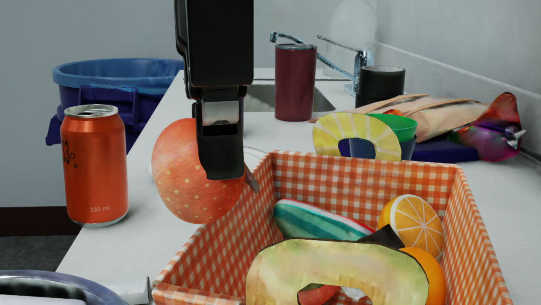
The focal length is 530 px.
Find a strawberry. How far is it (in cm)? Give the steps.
Location: (188, 176)
Edge pixels: (166, 127), (225, 214)
Size in pixels = √((225 − 166)² + (214 − 127)²) = 105 px
True size ≈ 5.3 cm
Depth = focal length × true size ÷ size in pixels = 530 × 5.3 ÷ 105 = 26.8 cm
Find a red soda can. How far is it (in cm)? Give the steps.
Location: (86, 164)
Edge pixels: (91, 104), (97, 226)
Size in pixels = √((97 − 91)² + (226 − 104)²) = 122 px
True size ≈ 13.2 cm
Depth = focal length × true size ÷ size in pixels = 530 × 13.2 ÷ 122 = 57.3 cm
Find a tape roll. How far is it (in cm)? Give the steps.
Location: (394, 86)
Edge pixels: (358, 80), (404, 83)
Size in pixels = √((404 − 358)² + (83 − 80)²) = 46 px
True size ≈ 8.9 cm
Depth = focal length × true size ÷ size in pixels = 530 × 8.9 ÷ 46 = 102.5 cm
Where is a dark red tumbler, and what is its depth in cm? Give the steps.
Location: (295, 105)
Edge pixels: (296, 43), (296, 121)
Size in pixels = 121 − 43 = 78 px
True size ≈ 15.7 cm
Depth = focal length × true size ÷ size in pixels = 530 × 15.7 ÷ 78 = 106.7 cm
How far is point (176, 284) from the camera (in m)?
0.284
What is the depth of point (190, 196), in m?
0.254
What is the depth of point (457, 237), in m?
0.400
